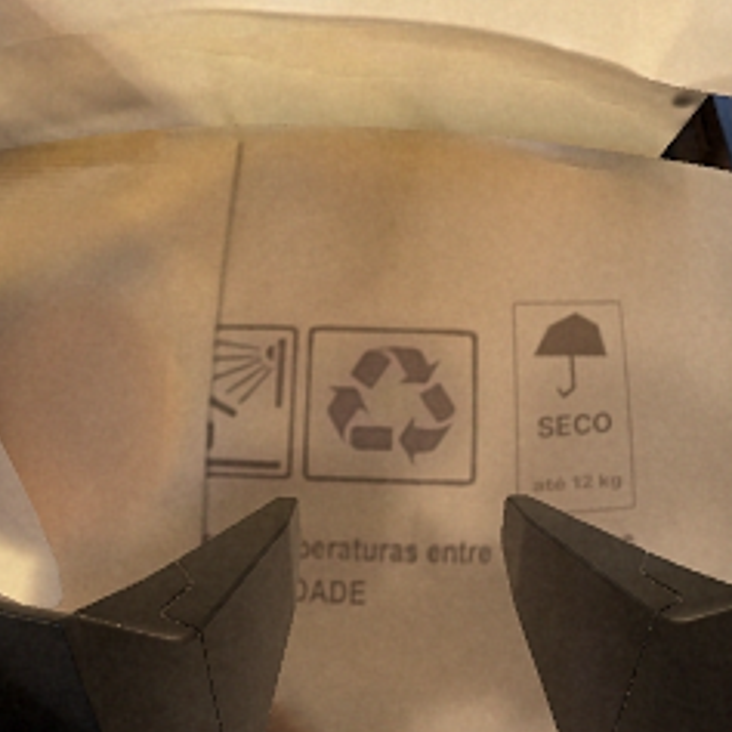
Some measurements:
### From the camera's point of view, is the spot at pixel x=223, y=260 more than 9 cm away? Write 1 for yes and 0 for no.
1

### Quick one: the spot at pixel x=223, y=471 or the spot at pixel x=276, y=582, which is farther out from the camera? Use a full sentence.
From the camera's viewpoint, the farther of the spot at pixel x=276, y=582 and the spot at pixel x=223, y=471 is the spot at pixel x=223, y=471.

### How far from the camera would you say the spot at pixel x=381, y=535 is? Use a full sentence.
The spot at pixel x=381, y=535 lies at roughly 19.4 cm from the camera.

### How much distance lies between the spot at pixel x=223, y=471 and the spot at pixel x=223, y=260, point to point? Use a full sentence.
Measured point to point, the spot at pixel x=223, y=471 and the spot at pixel x=223, y=260 are 7.7 cm apart.

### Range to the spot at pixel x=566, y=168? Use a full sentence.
The spot at pixel x=566, y=168 appears at a camera distance of 21.9 cm.

